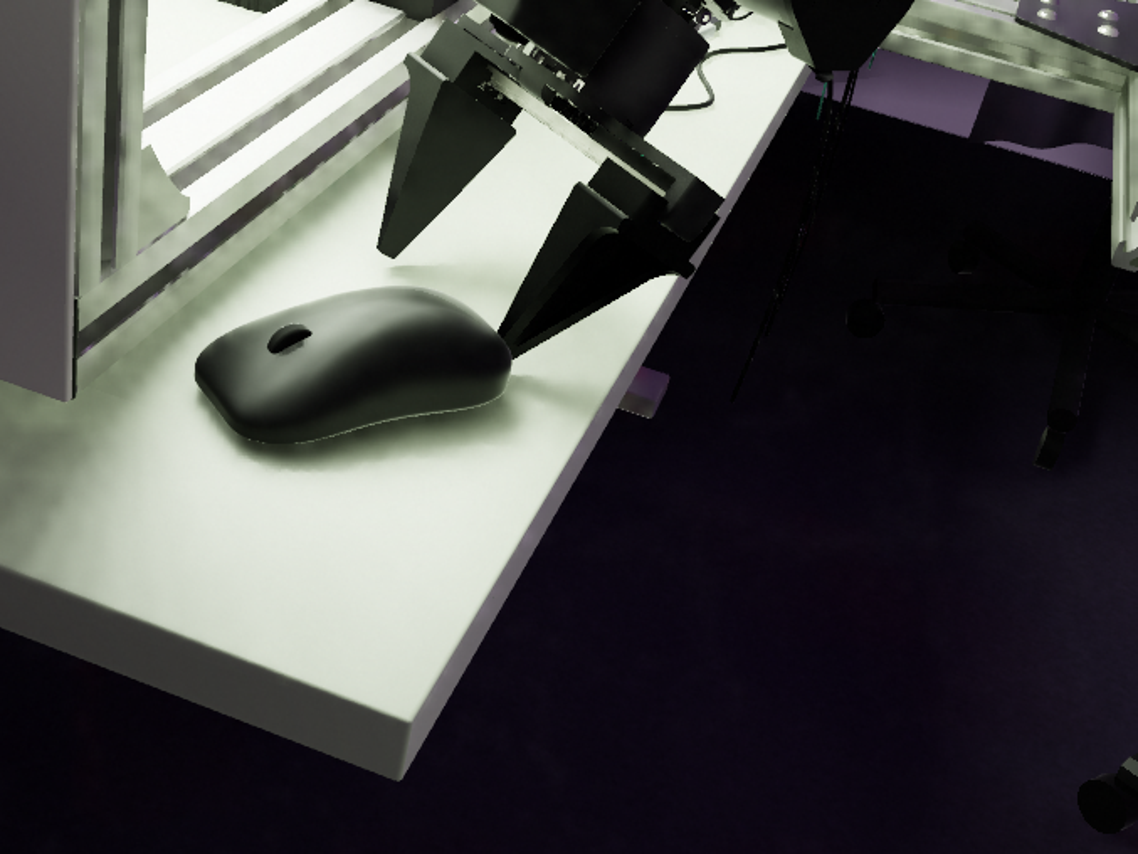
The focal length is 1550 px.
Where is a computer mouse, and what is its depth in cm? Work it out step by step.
Location: (310, 374)
Opposite edges: (203, 392), (495, 331)
Size in pixels = √((495 − 203)² + (392 − 331)²) = 298 px
Actual size ≈ 11.2 cm
Depth = focal length × actual size / size in pixels = 1550 × 11.2 / 298 = 58.3 cm
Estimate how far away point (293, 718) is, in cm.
46.3
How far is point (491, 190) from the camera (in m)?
0.758
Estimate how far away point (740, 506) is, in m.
1.927
